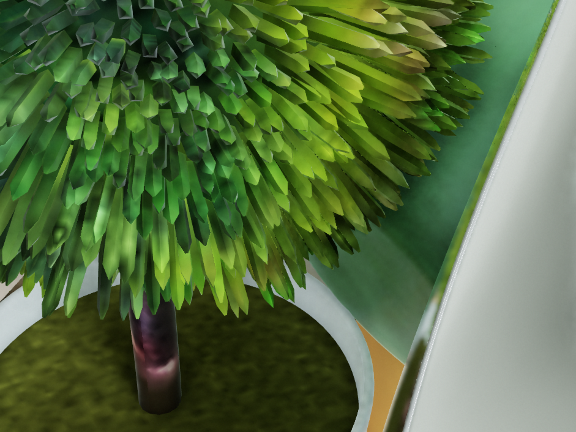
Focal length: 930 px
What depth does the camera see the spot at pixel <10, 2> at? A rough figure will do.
5 inches
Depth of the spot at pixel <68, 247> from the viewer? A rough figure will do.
6 inches
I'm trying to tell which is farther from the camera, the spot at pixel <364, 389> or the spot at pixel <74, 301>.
the spot at pixel <364, 389>
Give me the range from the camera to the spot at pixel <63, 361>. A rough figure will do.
9 inches
